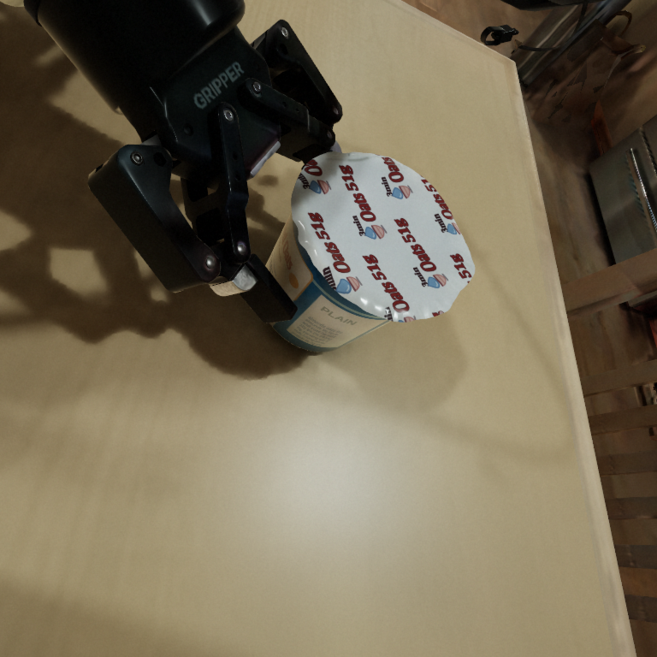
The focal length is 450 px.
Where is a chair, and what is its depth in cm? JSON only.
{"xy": [648, 267], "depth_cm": 49.4}
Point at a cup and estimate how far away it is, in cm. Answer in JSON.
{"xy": [343, 225], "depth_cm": 21.4}
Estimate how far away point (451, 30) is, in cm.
50.4
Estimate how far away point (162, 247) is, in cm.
18.1
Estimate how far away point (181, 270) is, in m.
0.185
